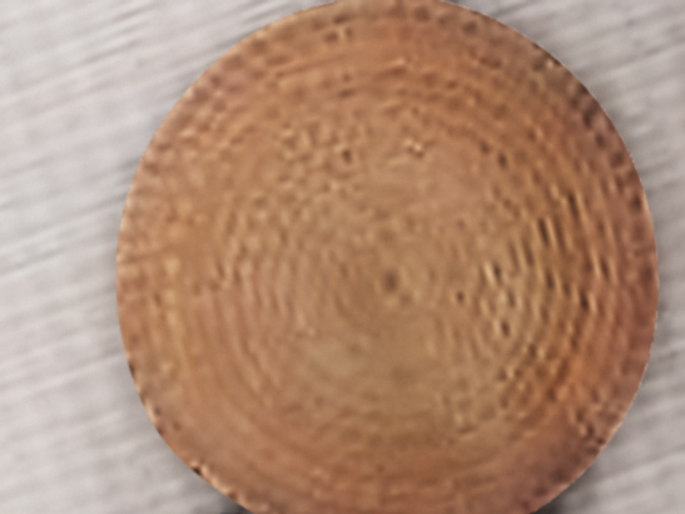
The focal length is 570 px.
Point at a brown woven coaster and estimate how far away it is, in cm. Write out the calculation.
Pixel: (395, 182)
Endpoints: (116, 276), (658, 276)
Size in pixels = 658 - 116 = 542 px
Physical size ~ 15.6 cm
Distance from the camera = focal length * physical size / size in pixels = 570 * 15.6 / 542 = 16.4 cm
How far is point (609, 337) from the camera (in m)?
0.17
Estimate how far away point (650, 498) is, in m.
0.17
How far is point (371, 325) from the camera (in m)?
0.17
